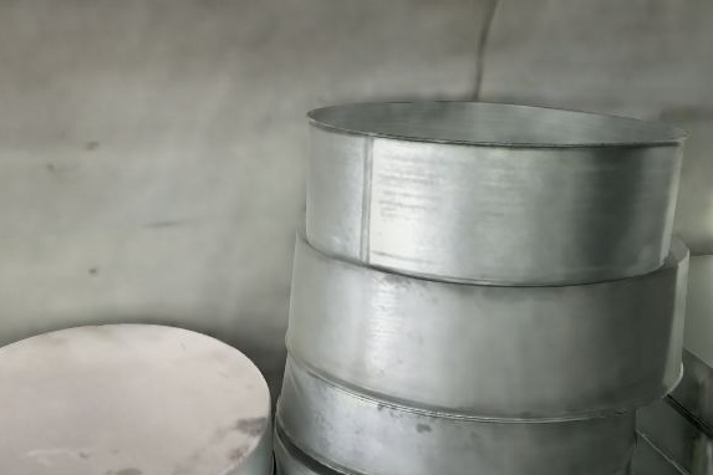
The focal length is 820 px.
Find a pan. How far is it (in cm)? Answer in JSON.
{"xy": [473, 167], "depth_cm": 44.5}
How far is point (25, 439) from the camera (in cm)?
51.6
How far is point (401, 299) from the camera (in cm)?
49.5
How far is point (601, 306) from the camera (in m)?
0.489
